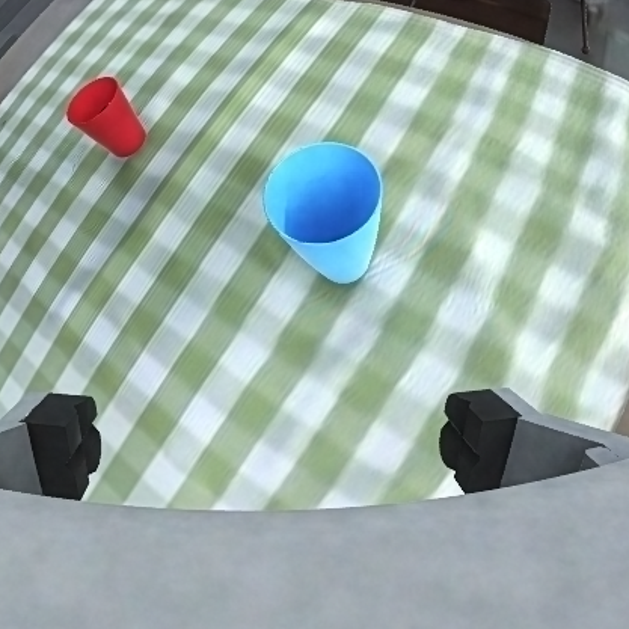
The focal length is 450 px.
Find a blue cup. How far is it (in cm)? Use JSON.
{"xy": [314, 219], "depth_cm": 35.0}
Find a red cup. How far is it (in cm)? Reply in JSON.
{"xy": [115, 135], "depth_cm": 45.4}
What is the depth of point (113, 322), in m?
0.426
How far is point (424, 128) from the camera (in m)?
0.390
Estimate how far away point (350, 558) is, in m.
0.035
